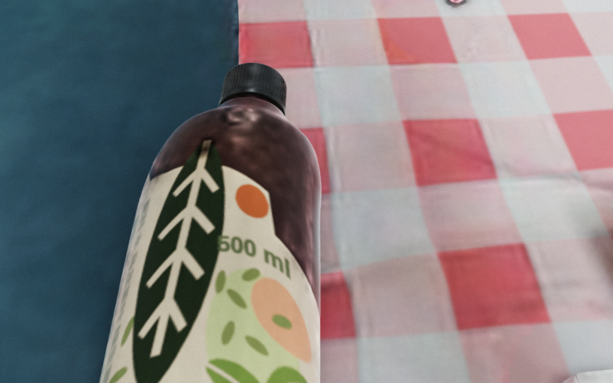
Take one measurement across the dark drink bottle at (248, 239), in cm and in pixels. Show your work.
True span ≈ 6.3 cm
Opposite edges: (129, 238), (320, 240)
Apparent span = √((320 − 129)² + (240 − 238)²) = 191 px
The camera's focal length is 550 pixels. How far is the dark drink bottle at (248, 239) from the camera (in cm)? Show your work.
Distance from the camera = focal length × true span / apparent span = 550 × 6.3 / 191 = 18.1 cm
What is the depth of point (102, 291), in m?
0.226
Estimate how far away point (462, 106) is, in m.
0.294
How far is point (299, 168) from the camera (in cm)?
19.6
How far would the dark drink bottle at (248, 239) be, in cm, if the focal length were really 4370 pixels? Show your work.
Distance from the camera = focal length × true span / apparent span = 4370 × 6.3 / 191 = 144.1 cm
